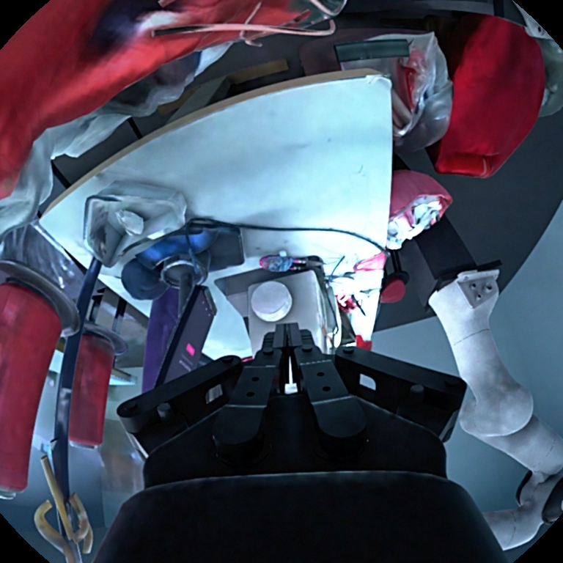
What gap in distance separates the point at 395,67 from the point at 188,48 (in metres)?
0.381

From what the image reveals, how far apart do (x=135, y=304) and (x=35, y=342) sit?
39.8 cm

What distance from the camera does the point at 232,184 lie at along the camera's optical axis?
28.9 centimetres

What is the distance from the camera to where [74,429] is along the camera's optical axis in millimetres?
207

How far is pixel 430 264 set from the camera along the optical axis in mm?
549

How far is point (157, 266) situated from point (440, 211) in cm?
59.2

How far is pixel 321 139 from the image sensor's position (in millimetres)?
248

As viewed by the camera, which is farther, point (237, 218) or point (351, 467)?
point (237, 218)

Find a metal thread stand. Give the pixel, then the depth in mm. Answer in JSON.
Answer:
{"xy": [72, 323], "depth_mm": 180}

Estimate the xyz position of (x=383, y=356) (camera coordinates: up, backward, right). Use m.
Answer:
(-0.031, -0.095, 0.042)

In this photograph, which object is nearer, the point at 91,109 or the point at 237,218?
the point at 91,109

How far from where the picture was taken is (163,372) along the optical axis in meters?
0.224

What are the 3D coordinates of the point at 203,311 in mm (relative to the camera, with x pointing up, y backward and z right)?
(-38, -303, -98)

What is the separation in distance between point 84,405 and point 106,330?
0.114m

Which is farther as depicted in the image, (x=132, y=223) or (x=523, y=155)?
(x=523, y=155)

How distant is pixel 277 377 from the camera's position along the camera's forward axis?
9.2 centimetres

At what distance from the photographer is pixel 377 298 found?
562mm

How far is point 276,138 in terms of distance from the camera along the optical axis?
0.244 metres

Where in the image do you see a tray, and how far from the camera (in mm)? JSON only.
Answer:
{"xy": [97, 220], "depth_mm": 255}

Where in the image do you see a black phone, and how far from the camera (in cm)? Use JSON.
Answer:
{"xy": [187, 331], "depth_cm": 26.4}
